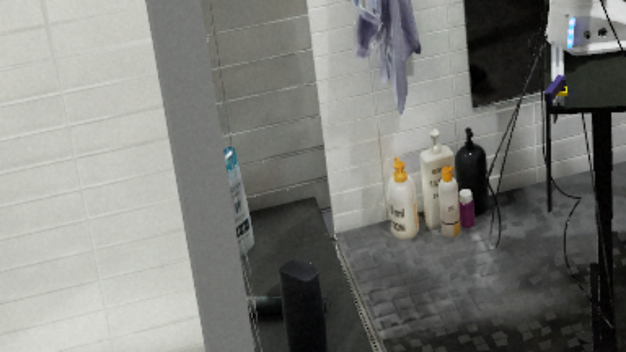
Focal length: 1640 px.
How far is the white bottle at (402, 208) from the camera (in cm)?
477.8
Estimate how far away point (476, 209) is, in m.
4.67
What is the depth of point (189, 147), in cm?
210.1
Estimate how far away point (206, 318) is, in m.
2.22
